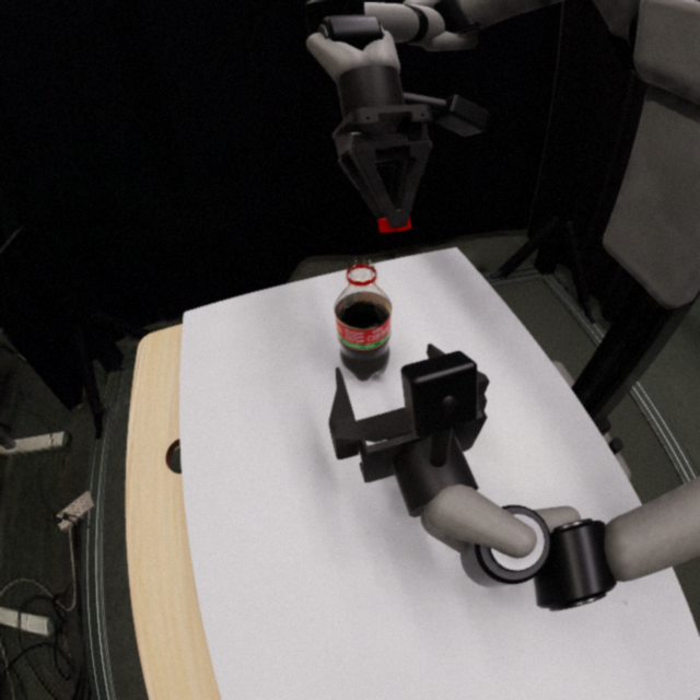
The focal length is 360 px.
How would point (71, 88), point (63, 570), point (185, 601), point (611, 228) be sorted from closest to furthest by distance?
point (185, 601) < point (611, 228) < point (71, 88) < point (63, 570)

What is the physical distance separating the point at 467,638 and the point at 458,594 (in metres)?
0.05

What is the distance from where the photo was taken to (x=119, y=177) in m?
0.95

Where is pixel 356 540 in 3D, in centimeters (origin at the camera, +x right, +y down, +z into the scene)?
(0.6, 18.7, 31.8)

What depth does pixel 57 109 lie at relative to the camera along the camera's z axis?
2.270 feet

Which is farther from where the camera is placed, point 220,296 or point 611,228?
point 220,296

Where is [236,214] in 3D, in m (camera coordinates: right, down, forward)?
(-0.396, -0.472, 1.152)

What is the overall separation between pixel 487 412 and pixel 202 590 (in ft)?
1.22

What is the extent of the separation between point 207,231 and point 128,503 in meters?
0.97

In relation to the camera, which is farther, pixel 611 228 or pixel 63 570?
pixel 63 570

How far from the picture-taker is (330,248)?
5.473 feet

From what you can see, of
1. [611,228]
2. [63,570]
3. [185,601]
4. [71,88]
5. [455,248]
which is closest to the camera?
[185,601]

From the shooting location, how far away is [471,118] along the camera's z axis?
268mm

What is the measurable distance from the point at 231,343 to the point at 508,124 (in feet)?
5.23

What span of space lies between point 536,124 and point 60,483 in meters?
2.62

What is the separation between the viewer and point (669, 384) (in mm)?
1129

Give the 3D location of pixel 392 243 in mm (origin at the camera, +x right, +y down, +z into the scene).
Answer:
(203, -514, 1669)

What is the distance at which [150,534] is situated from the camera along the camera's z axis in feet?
1.11

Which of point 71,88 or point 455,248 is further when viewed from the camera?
point 71,88

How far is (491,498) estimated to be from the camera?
0.33 metres

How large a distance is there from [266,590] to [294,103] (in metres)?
1.47

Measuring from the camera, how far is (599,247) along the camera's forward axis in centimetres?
125.5

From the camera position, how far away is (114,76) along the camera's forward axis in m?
0.69
